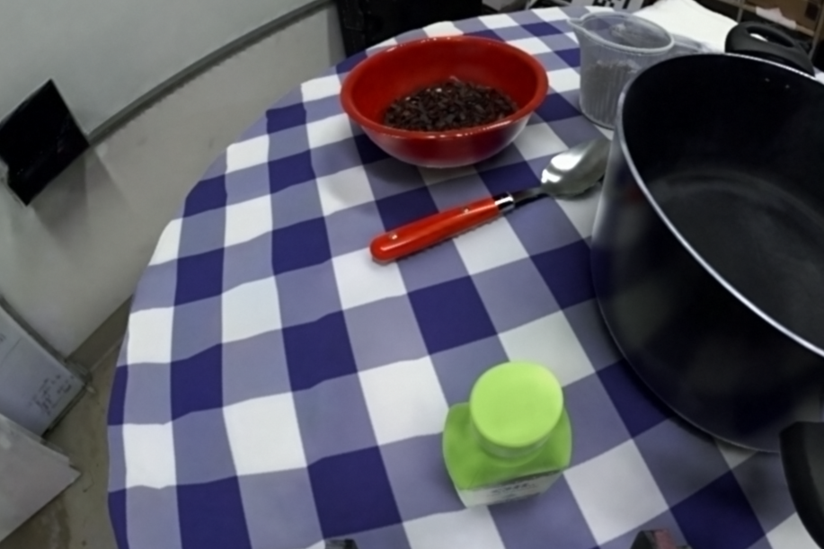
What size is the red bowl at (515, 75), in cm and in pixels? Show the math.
True size ≈ 14.8 cm
Opposite edges: (340, 101), (541, 101)
Size in the image = 541 - 340 = 201 px
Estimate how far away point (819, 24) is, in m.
1.209
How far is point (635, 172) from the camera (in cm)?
17.5
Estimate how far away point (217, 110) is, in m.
1.085
